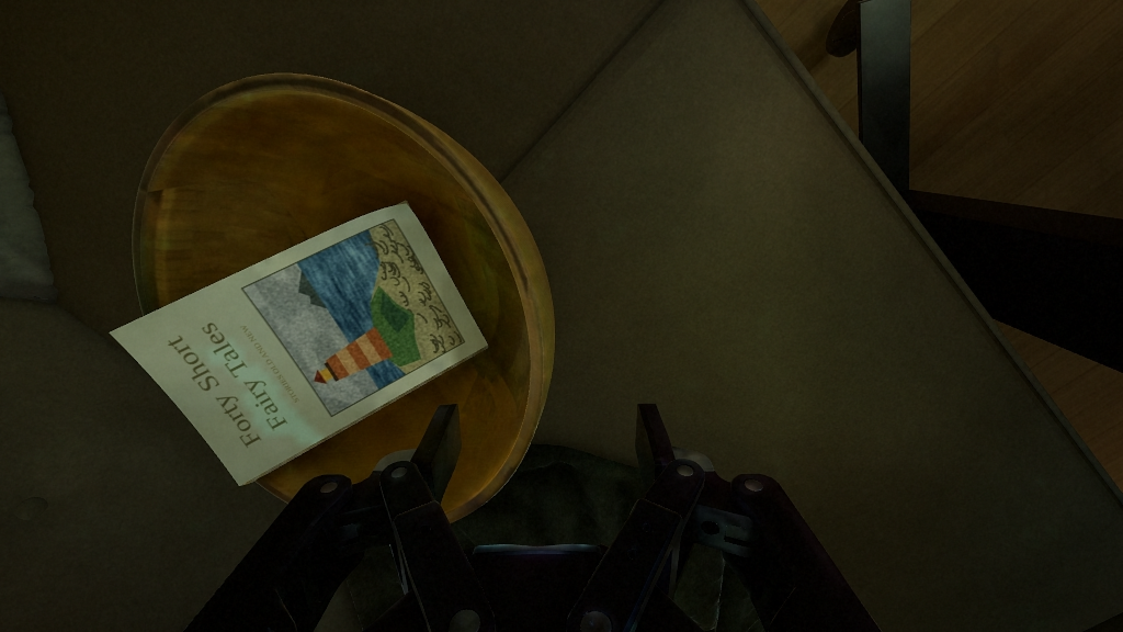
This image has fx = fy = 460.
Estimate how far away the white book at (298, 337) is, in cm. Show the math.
Actual size ≈ 12.6 cm
Edge pixels: (257, 263), (348, 427)
Apparent size = sqrt((348 - 257)^2 + (427 - 263)^2) = 188 px
Distance from the camera = focal length * actual size / apparent size = 460 * 12.6 / 188 = 30.8 cm
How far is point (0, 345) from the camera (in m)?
0.369
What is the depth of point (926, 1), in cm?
68.6
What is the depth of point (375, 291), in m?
0.323
